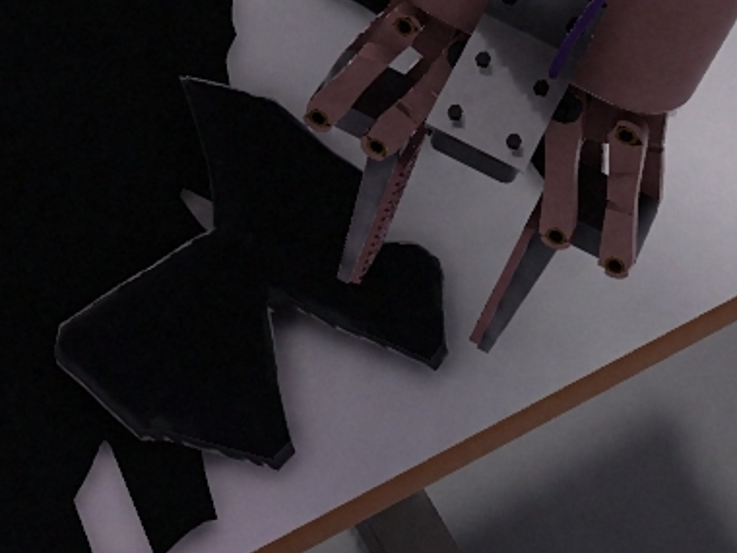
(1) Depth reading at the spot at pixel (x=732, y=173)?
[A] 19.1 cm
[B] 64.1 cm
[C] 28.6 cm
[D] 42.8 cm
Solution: B
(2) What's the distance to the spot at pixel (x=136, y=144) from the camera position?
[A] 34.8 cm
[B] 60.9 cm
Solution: B
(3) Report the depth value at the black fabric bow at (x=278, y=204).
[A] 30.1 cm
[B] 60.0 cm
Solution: B
